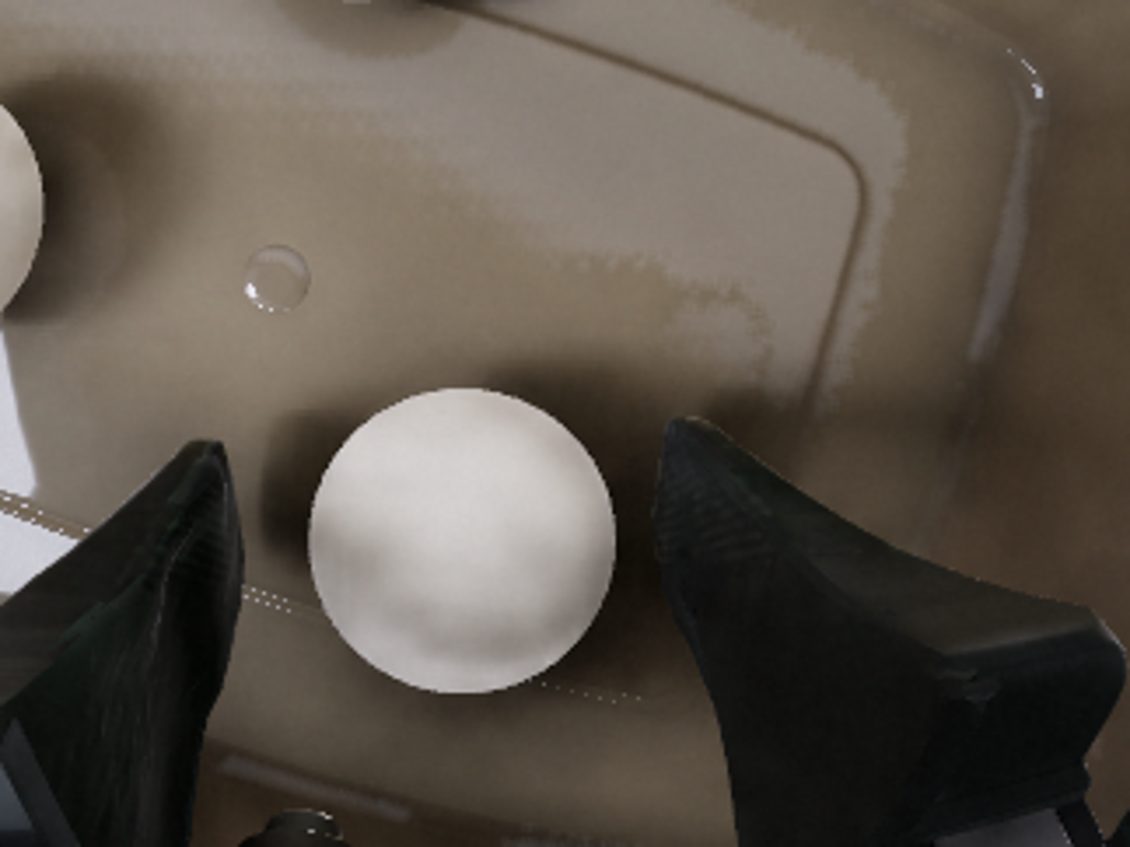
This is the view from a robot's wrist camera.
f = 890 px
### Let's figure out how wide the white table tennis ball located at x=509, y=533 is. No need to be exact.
0.04 meters

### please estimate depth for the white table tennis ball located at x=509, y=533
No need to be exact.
0.10 meters

